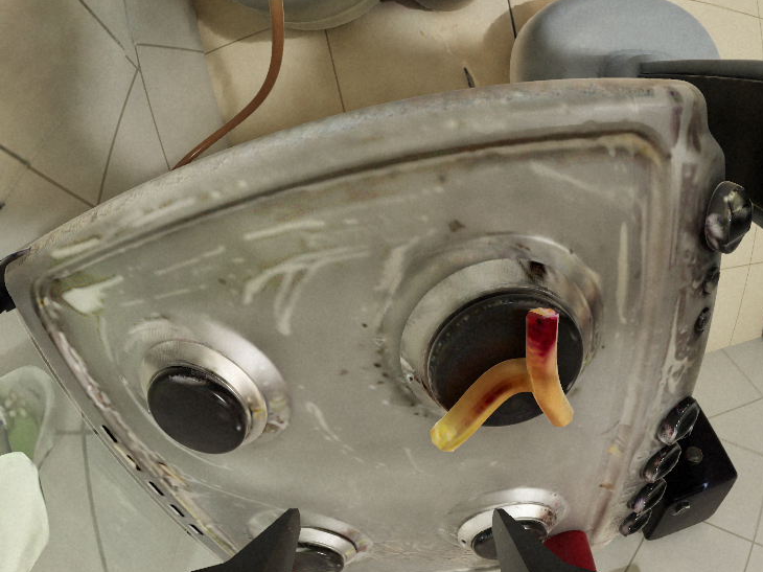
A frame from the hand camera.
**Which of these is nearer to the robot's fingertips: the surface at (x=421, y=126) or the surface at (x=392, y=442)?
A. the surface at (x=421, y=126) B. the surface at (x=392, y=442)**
A. the surface at (x=421, y=126)

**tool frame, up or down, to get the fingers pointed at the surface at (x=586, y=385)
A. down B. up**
A. down

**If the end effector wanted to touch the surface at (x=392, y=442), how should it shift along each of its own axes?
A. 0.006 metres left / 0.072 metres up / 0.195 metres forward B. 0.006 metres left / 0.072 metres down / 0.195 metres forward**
B. 0.006 metres left / 0.072 metres down / 0.195 metres forward

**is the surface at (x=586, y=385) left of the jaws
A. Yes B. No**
B. No

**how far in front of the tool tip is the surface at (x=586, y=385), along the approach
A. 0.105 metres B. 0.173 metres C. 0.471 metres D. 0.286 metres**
B. 0.173 metres

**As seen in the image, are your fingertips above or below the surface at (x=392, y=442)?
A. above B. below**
B. below

